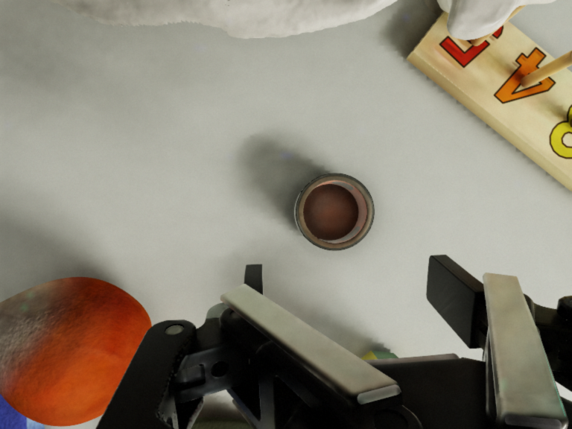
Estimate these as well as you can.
> what's the real distance the surface at (331, 88) to the surface at (285, 173)
2.5 inches.
> Depth estimate for the surface at (285, 173), please.
9.8 inches.
> What's the distance to the surface at (440, 149) from the camera position?
9.9 inches.
> What's the camera depth reading for the surface at (277, 261)?
9.8 inches.
